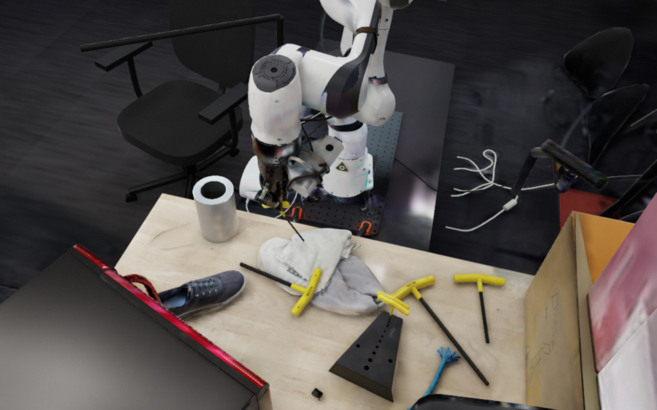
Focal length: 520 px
At what distance from the camera does pixel (180, 370) appear in inches? 33.5
Estimate the distance between the camera and the black stand at (375, 362). (in inches) 44.8
depth from camera for the white grey cloth at (285, 264)
(in inches) 51.5
Which is farther away in this picture, pixel (352, 364) or the silver metal cylinder at (221, 219)? silver metal cylinder at (221, 219)
I'd like to know which is nearer the camera: the grey sneaker shoe at (188, 296) or pixel (283, 95). pixel (283, 95)
